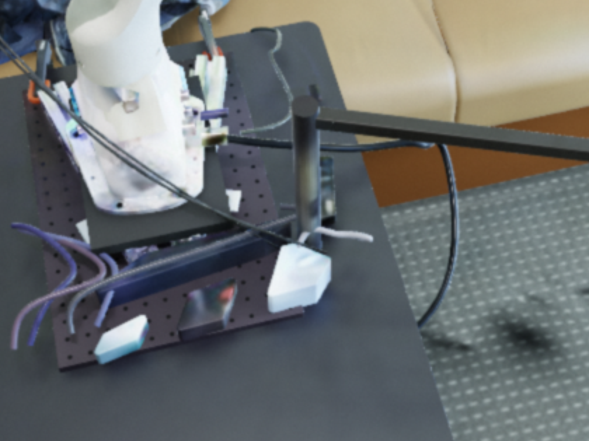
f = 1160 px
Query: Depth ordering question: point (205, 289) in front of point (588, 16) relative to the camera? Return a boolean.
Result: True
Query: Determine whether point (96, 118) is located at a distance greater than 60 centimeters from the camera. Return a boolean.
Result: True
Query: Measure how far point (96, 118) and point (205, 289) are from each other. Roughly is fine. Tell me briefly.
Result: Straight line: 26 centimeters.
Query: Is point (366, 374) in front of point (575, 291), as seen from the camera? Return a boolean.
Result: True
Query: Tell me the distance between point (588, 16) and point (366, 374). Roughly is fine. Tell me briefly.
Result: 102 centimeters
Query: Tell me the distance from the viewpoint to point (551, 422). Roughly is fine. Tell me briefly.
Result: 217 centimeters or so.
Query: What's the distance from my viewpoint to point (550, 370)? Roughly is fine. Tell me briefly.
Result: Depth: 222 centimeters.
